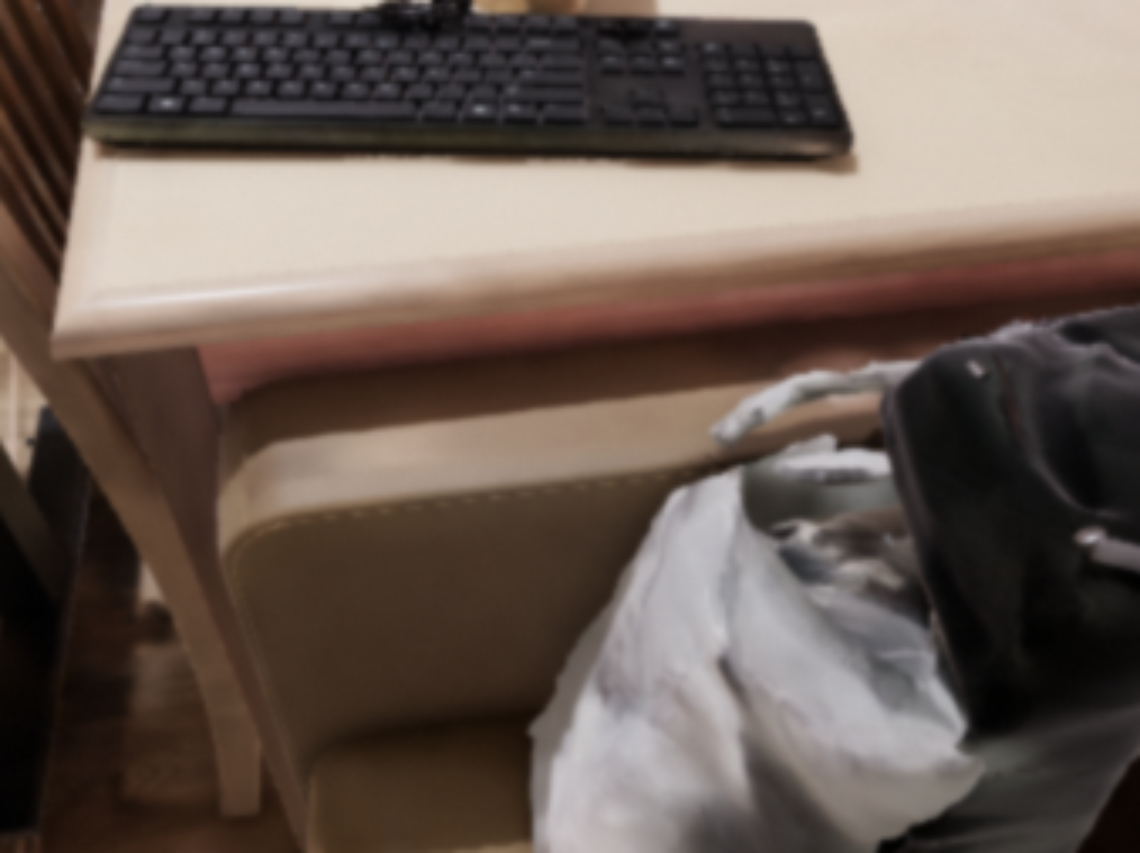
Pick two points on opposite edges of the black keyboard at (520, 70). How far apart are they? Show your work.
True size ~ 44.4 cm
Endpoints: (108, 63), (832, 77)
Size in pixels = sqrt((832 - 108)**2 + (77 - 63)**2) = 724 px
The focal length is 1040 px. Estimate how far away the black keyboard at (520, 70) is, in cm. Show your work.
Depth = focal length * true size / size in pixels = 1040 * 44.4 / 724 = 63.8 cm
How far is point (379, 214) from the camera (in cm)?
58.1
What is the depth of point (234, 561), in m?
0.556
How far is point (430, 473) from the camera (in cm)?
55.5
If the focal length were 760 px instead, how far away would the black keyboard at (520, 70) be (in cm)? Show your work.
Depth = focal length * true size / size in pixels = 760 * 44.4 / 724 = 46.6 cm
